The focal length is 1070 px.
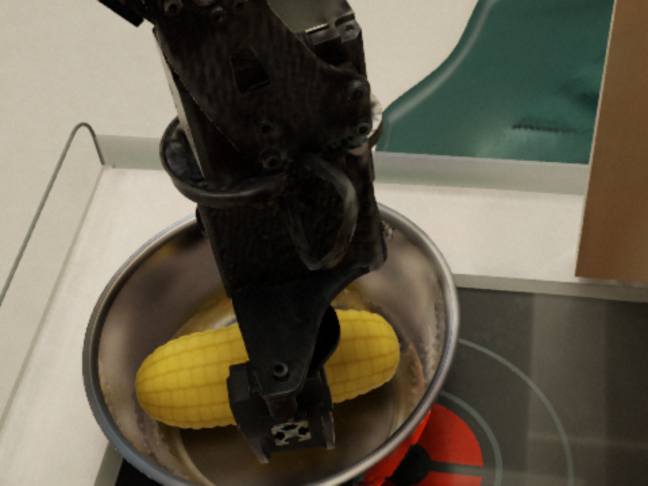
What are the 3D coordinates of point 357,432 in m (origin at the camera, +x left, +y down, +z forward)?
(-0.011, 0.064, 0.361)

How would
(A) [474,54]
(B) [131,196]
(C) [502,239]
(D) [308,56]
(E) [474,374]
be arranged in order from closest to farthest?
(D) [308,56], (E) [474,374], (C) [502,239], (B) [131,196], (A) [474,54]

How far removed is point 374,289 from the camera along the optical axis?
384 millimetres

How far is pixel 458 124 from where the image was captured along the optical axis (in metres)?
1.053

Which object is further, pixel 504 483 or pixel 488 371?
pixel 488 371

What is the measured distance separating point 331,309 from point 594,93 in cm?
81.6

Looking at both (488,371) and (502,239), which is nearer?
(488,371)

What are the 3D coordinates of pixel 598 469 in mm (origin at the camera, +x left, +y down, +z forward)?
(-89, 73, 347)

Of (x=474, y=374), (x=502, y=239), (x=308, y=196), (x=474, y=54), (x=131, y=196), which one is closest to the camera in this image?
(x=308, y=196)

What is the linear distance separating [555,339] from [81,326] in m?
0.176

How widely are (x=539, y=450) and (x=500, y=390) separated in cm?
2.6

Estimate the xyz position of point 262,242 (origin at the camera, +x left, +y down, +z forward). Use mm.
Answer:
(17, 0, 288)

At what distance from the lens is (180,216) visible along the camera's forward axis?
1.443 feet

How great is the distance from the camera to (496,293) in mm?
396

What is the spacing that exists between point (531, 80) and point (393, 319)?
759 millimetres

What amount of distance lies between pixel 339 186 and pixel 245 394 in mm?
75

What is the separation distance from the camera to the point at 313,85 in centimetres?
24.6

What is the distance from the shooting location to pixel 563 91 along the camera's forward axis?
3.532ft

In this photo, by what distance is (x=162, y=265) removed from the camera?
368 mm

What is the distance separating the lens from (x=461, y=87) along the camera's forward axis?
1.090m

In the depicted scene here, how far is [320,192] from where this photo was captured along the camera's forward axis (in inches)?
10.93

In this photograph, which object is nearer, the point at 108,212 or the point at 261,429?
the point at 261,429
